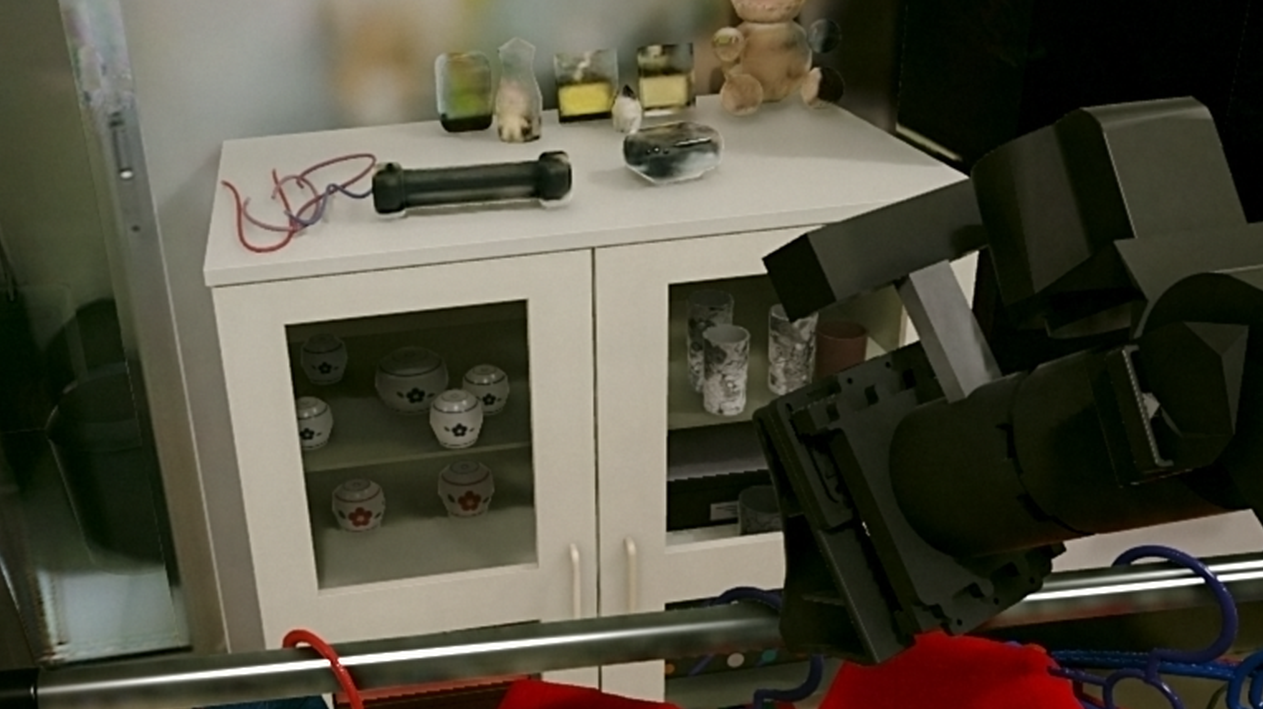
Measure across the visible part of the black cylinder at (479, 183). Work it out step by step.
Real size ≈ 21.0 cm
Opposite edges: (372, 191), (571, 177)
Apparent size = √((571 − 372)² + (191 − 177)²) = 199 px
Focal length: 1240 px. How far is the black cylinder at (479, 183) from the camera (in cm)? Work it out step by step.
Distance from the camera = focal length × real size ÷ apparent size = 1240 × 21.0 ÷ 199 = 130.9 cm
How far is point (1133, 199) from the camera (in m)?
0.348
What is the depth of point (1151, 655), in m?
0.649
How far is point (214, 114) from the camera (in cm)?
169.3
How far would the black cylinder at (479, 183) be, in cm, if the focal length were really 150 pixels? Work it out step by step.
Distance from the camera = focal length × real size ÷ apparent size = 150 × 21.0 ÷ 199 = 15.8 cm
